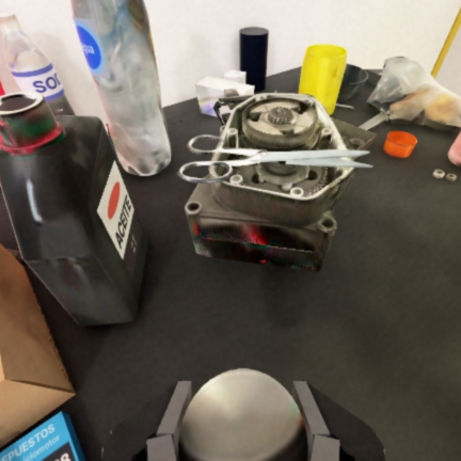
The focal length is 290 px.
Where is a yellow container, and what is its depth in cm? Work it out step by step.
Location: (316, 76)
Edges: (301, 72), (341, 82)
Span in pixels = √((341 - 301)² + (82 - 72)²) = 41 px
True span ≈ 8.1 cm
Distance from the camera = focal length · true span / span in pixels = 290 · 8.1 / 41 = 57.3 cm
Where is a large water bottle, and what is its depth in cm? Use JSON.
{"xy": [111, 45], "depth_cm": 33.9}
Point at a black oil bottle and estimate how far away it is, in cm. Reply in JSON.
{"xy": [54, 205], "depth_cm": 21.1}
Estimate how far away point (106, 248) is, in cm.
25.1
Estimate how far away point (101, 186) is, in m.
0.251
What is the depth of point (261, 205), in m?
0.255
